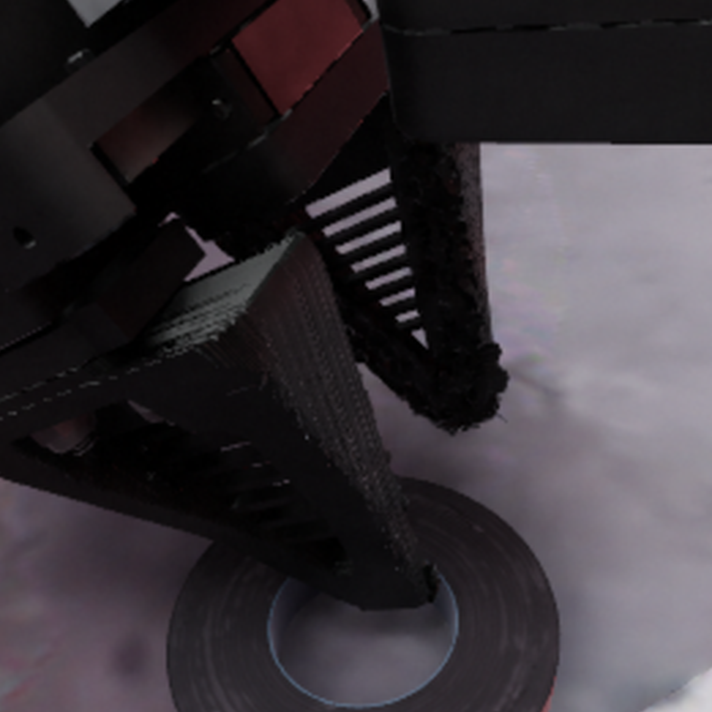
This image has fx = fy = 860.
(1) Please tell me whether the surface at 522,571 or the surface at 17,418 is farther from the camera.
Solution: surface at 522,571
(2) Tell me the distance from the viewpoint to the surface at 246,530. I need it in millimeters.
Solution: 144
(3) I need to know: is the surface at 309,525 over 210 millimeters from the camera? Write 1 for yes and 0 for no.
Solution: 0
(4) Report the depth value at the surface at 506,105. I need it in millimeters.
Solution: 83
